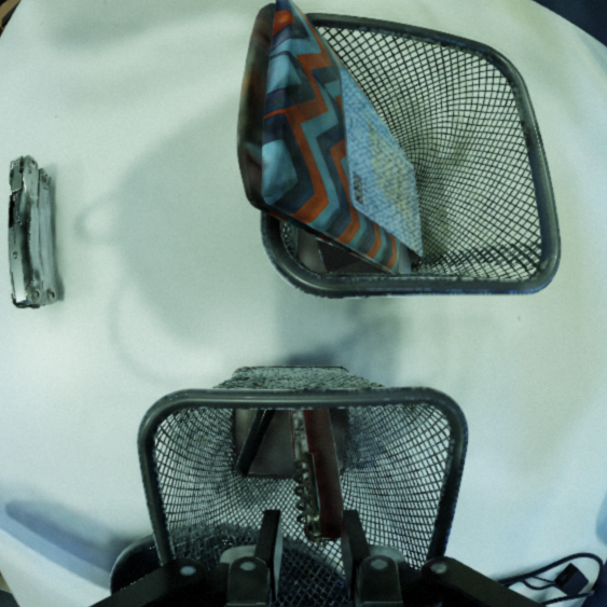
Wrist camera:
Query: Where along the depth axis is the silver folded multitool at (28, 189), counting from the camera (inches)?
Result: 6.0 in.
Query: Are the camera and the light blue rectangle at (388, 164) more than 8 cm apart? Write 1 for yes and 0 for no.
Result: 1
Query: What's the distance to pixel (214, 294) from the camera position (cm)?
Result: 19.1 cm.
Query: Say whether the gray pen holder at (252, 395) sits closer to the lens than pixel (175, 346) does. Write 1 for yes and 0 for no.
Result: 1
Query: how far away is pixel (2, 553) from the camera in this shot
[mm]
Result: 168 mm.
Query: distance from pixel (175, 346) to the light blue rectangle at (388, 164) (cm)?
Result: 15.0 cm.
